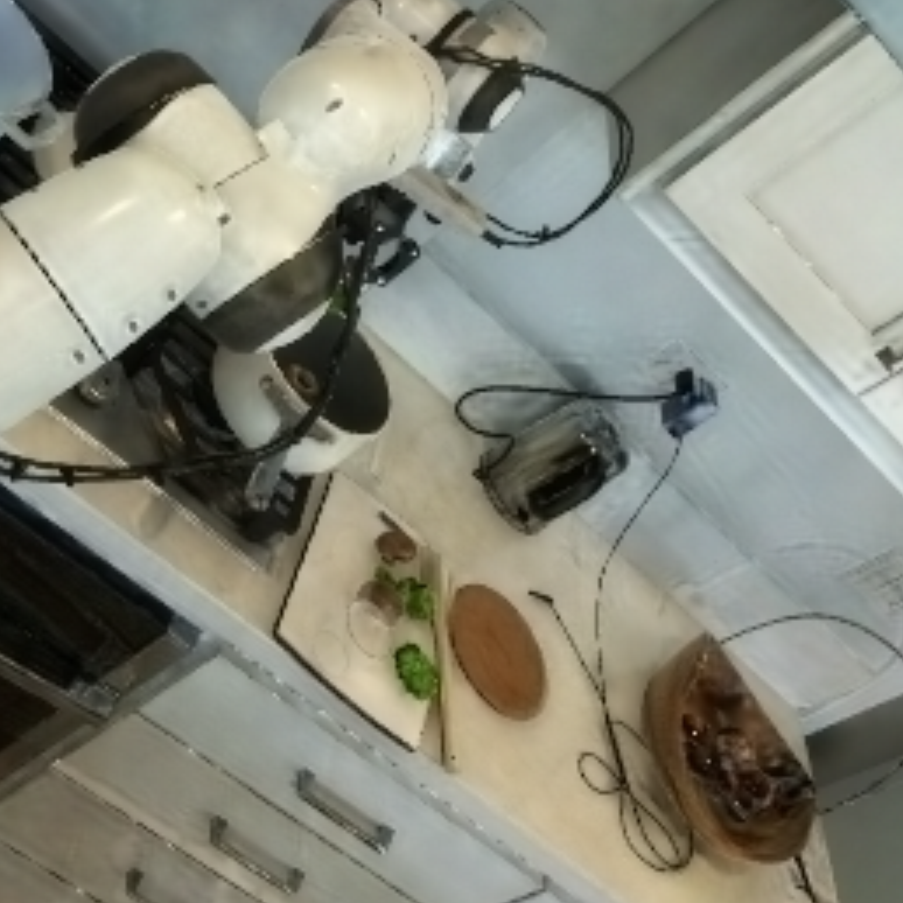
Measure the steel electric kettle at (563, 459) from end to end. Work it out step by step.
Real span ~ 20.3 cm
Endpoints: (498, 500), (617, 427)
Span in pixels = sqrt((617 - 498)**2 + (500 - 427)**2) = 140 px
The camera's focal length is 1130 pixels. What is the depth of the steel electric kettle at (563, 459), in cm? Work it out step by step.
Distance = focal length * real span / span in pixels = 1130 * 20.3 / 140 = 163.8 cm
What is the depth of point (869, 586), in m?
1.874
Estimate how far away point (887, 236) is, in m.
1.195
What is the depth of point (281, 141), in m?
0.755
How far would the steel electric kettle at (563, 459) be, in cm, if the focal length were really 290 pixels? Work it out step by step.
Distance = focal length * real span / span in pixels = 290 * 20.3 / 140 = 42.0 cm
